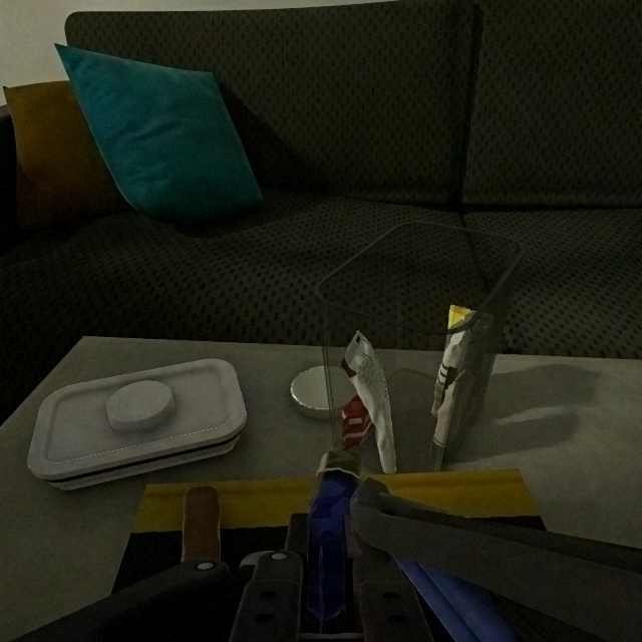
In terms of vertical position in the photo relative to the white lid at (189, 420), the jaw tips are further down.
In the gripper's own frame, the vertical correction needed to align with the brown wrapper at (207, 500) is 0.6 in down.
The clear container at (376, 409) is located 6.9 in from the end effector's fingertips.
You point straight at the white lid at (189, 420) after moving 4.2 in to the left and 0.5 in up.
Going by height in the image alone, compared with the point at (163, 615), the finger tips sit higher.
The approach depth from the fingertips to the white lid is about 9.0 in.
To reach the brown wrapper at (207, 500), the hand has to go left.
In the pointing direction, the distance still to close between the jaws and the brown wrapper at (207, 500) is 4.2 in.
